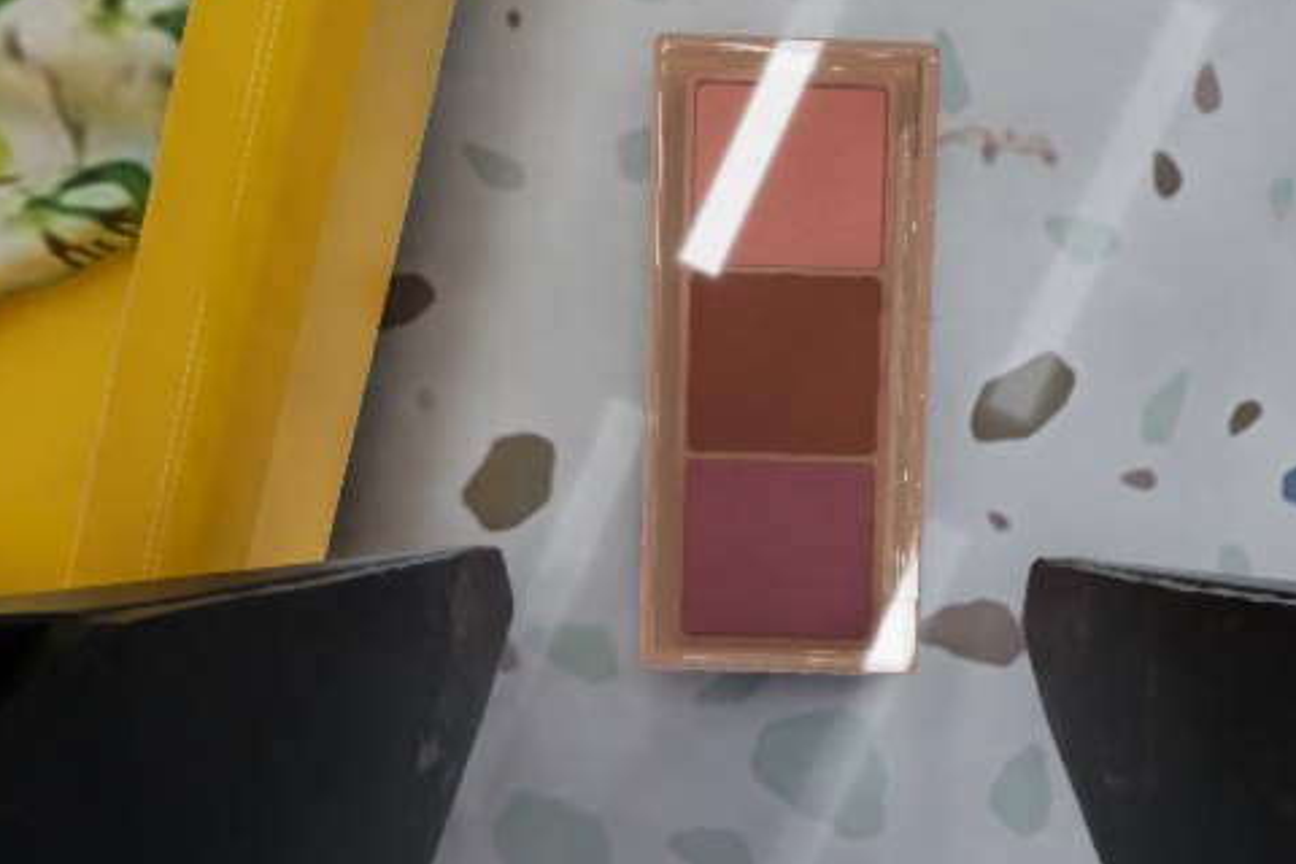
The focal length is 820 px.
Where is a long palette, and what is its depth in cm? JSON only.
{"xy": [811, 311], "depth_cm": 13.3}
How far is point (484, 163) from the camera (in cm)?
14.2
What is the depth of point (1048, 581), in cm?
9.8
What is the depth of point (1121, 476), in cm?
14.7
